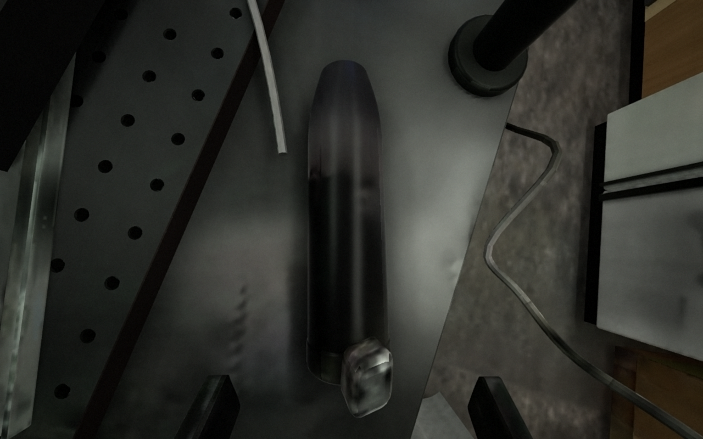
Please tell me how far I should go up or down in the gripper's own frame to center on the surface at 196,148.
up: 7.0 centimeters
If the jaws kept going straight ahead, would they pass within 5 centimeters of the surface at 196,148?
no
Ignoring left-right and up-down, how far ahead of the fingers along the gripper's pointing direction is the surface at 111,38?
9.0 centimeters
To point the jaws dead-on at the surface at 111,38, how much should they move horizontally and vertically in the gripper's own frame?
left: 12.2 centimeters, up: 12.0 centimeters
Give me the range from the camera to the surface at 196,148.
12.6 centimeters
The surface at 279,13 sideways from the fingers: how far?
left: 4.5 centimeters
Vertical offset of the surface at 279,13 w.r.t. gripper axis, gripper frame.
up: 13.9 centimeters
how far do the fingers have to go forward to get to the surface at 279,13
13.1 centimeters
